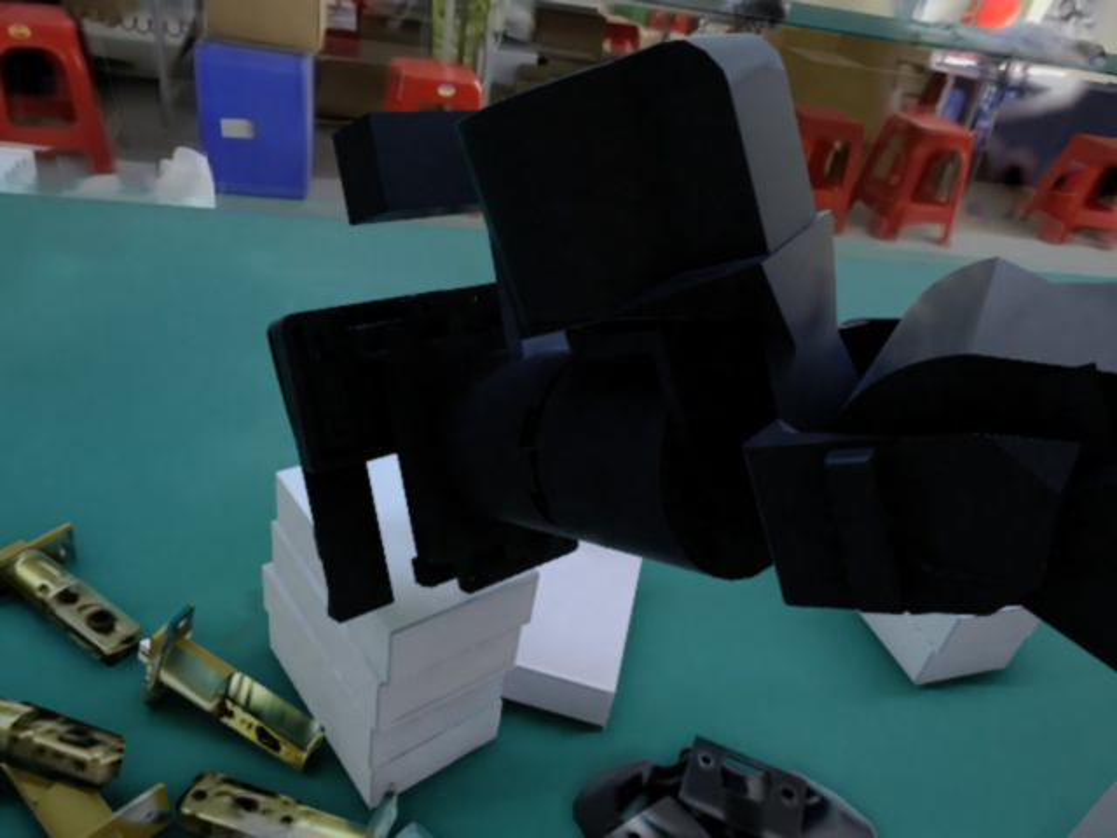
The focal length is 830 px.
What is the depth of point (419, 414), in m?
0.258
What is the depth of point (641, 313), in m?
0.173
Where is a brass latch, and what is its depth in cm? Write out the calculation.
Position in the image: (295, 727)
Endpoints: (150, 637), (280, 759)
Size in the image = √((280 − 150)² + (759 − 637)²) = 178 px
Real size ≈ 8.3 cm
Depth = focal length × real size ÷ size in the image = 830 × 8.3 ÷ 178 = 38.7 cm
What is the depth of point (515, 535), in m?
0.282
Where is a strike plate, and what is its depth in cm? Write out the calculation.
Position in the image: (709, 809)
Endpoints: (684, 774), (802, 822)
Size in the image = √((802 − 684)² + (822 − 774)²) = 127 px
Real size ≈ 5.7 cm
Depth = focal length × real size ÷ size in the image = 830 × 5.7 ÷ 127 = 37.3 cm
